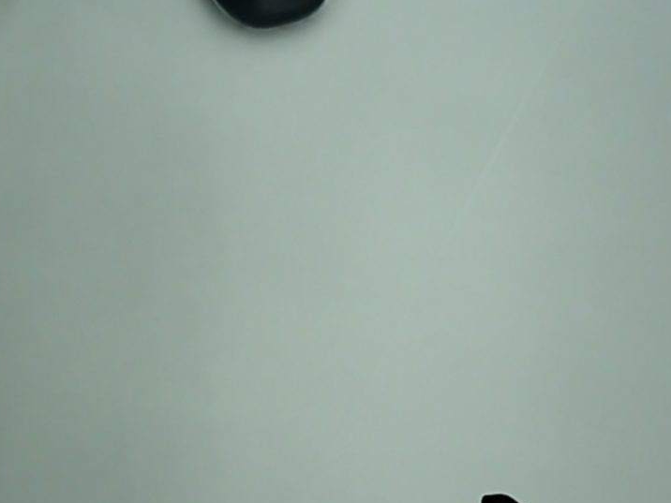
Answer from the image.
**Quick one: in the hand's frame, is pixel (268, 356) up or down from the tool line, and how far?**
For the arm to point straight at pixel (268, 356), its up/down shift in the tool frame is 10.7 centimeters down.

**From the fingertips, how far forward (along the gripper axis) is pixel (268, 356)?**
Something like 19.9 centimeters.

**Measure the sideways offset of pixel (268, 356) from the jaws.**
1.5 centimeters right or so.

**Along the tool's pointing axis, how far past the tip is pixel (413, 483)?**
Close to 16.5 centimeters.

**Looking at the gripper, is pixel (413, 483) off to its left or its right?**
I'm going with right.

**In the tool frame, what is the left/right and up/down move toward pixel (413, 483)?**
The gripper should go 6.5 centimeters right and 13.7 centimeters down.

